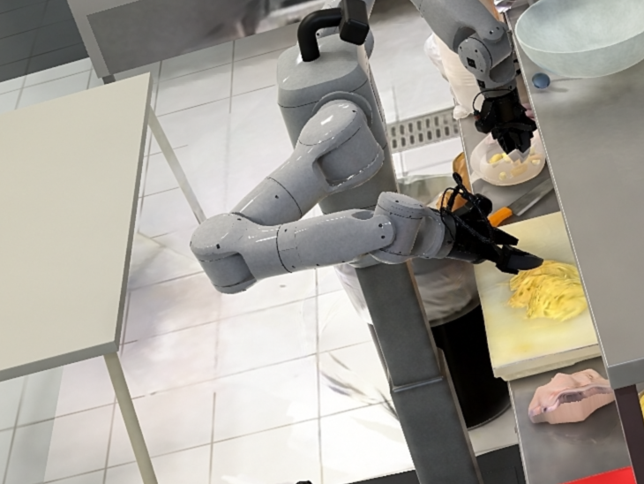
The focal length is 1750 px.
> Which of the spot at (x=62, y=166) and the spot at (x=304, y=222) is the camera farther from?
the spot at (x=62, y=166)
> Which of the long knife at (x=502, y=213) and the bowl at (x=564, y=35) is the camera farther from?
the long knife
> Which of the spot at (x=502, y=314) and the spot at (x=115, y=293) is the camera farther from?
the spot at (x=115, y=293)
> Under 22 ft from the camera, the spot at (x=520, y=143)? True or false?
true
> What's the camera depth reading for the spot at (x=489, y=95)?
roughly 11.5 ft
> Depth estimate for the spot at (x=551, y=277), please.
roughly 10.5 ft
